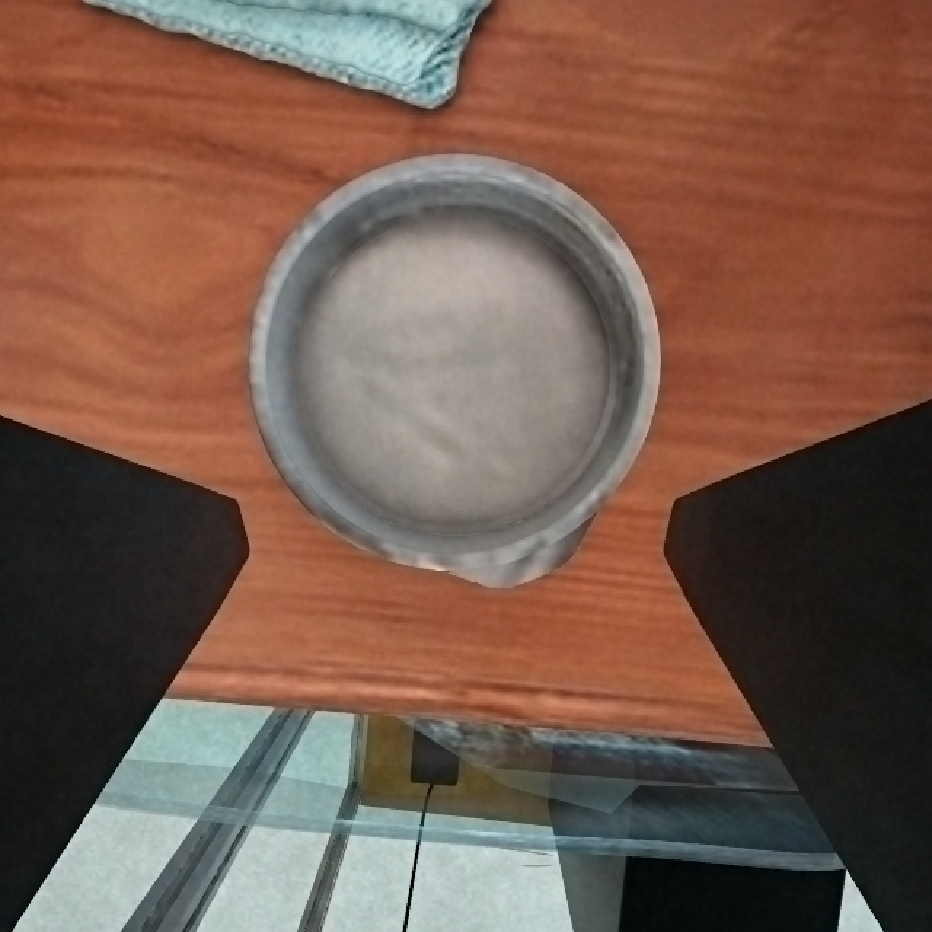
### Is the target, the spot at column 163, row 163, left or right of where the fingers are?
left

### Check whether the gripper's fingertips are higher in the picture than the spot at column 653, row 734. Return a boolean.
True

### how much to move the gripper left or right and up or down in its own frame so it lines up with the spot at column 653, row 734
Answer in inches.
2.2 right and 3.4 down

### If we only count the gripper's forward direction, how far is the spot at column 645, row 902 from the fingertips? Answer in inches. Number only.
4.2

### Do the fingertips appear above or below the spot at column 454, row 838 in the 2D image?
Above

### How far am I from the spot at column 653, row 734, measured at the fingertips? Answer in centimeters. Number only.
10.4

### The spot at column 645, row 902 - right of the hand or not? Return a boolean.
True

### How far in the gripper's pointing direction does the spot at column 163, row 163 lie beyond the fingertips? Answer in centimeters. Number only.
8.3

